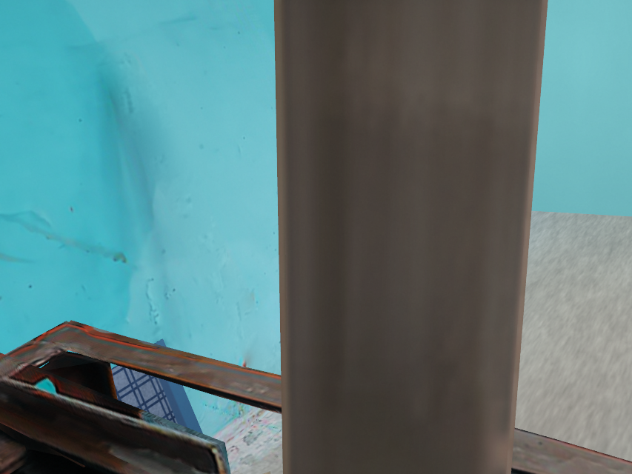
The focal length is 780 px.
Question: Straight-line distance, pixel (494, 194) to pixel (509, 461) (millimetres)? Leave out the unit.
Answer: 41

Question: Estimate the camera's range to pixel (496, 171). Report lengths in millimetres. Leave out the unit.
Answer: 102

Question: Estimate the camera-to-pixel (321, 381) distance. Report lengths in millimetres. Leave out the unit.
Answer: 111

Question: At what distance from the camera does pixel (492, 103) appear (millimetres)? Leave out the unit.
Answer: 99

